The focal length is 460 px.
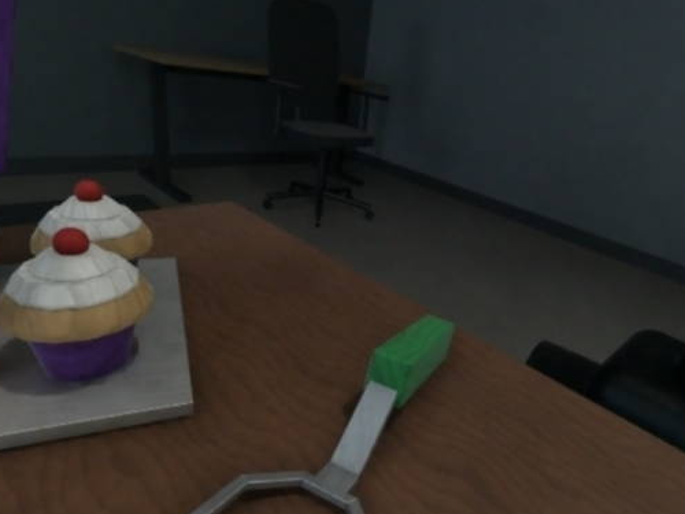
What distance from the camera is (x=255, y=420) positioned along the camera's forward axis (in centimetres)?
18.0

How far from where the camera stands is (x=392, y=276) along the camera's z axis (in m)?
2.069

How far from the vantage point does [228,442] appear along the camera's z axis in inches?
6.66

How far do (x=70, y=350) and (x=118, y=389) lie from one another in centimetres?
2.2

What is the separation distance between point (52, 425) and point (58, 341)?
27mm

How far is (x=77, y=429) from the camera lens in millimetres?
165

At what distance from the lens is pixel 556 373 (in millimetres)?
497

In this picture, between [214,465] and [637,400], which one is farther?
[637,400]

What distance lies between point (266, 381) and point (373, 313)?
0.083 m

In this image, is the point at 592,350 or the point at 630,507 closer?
the point at 630,507

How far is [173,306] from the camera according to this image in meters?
0.237

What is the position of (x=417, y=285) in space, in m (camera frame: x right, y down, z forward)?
(0.339, 0.128, 2.003)

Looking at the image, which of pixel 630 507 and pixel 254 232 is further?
pixel 254 232

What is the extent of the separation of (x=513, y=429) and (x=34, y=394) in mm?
181

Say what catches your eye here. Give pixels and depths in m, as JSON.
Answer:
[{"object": "cupcake", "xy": [71, 324], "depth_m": 0.163}]

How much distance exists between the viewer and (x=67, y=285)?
0.165m

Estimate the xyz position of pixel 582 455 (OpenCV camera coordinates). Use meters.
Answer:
(0.098, 0.080, 0.173)

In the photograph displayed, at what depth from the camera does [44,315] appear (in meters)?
0.162
